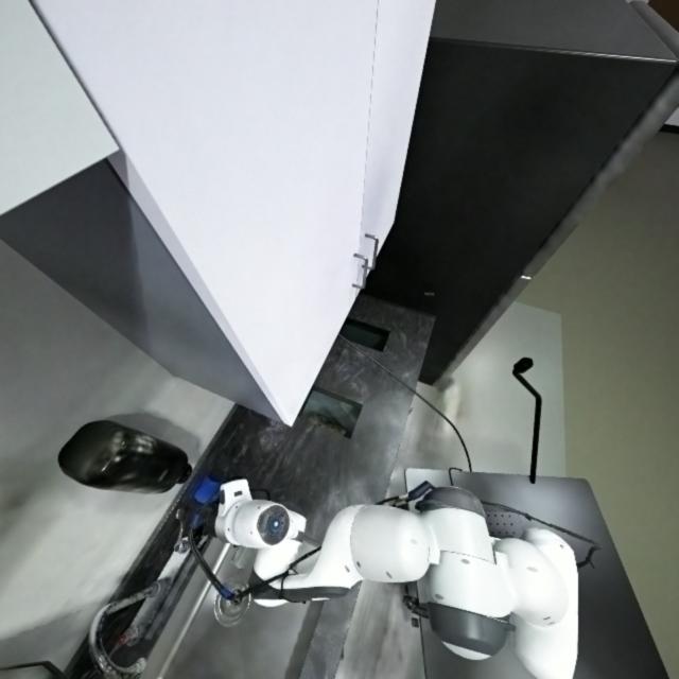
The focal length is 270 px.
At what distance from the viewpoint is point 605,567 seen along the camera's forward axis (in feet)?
2.965

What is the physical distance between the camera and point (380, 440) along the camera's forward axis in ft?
3.316

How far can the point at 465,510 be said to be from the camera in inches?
18.05

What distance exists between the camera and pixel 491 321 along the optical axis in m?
1.297

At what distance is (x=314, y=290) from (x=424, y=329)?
955 mm

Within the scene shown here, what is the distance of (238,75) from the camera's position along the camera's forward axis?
0.176 meters

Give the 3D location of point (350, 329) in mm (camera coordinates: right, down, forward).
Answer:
(62, -56, 1474)

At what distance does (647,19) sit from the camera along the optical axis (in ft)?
2.533

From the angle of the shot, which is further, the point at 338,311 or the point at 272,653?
the point at 272,653

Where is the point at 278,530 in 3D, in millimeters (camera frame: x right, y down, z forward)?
(-126, 395, 550)

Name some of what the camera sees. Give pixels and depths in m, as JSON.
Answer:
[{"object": "door", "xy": [388, 129], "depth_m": 0.535}, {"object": "faucet", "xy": [101, 660], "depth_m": 0.515}]

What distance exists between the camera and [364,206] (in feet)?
1.809

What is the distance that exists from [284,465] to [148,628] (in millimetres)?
529

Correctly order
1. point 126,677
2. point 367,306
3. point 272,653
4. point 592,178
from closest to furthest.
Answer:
point 126,677 < point 592,178 < point 272,653 < point 367,306

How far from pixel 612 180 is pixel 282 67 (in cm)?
97.5

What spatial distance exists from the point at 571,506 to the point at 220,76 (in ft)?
4.858

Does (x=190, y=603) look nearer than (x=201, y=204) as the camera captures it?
No

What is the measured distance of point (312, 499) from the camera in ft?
2.986
